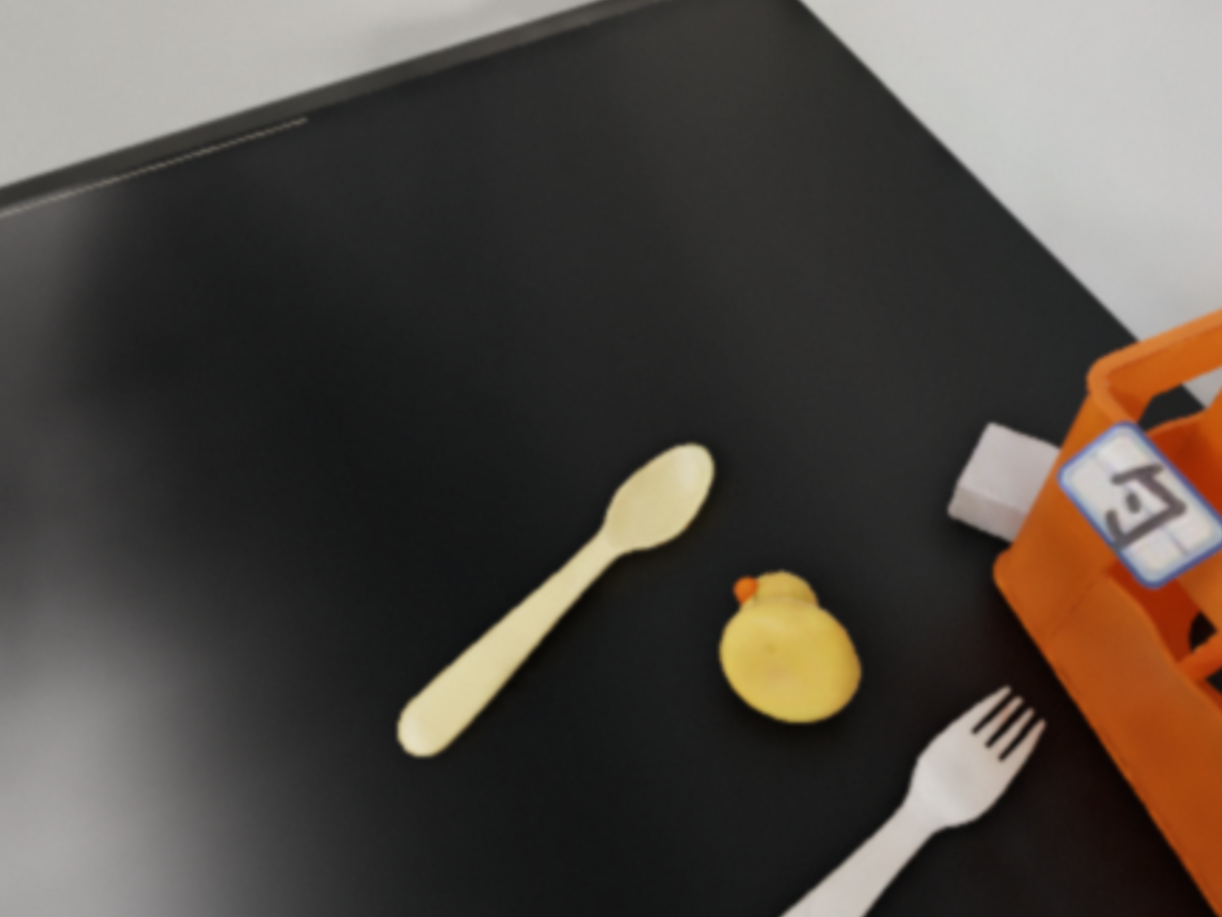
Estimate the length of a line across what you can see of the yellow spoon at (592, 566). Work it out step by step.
Physical span: about 15.9 cm
Opposite edges: (409, 750), (708, 451)
Span in the image = sqrt((708 - 409)^2 + (750 - 451)^2) = 423 px
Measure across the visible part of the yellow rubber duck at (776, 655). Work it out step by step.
Physical span: about 4.3 cm
Opposite edges: (736, 690), (826, 613)
Span in the image = sqrt((826 - 736)^2 + (690 - 613)^2) = 118 px
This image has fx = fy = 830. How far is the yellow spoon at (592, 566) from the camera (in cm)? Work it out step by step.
Depth = focal length * physical span / span in the image = 830 * 15.9 / 423 = 31.2 cm
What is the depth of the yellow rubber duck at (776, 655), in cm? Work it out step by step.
Depth = focal length * physical span / span in the image = 830 * 4.3 / 118 = 30.2 cm
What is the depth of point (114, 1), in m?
0.628
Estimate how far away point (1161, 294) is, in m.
0.359
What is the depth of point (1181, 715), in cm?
23.2
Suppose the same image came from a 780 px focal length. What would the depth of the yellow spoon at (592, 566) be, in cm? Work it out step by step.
Depth = focal length * physical span / span in the image = 780 * 15.9 / 423 = 29.3 cm
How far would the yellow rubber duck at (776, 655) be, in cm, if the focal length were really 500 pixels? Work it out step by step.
Depth = focal length * physical span / span in the image = 500 * 4.3 / 118 = 18.2 cm
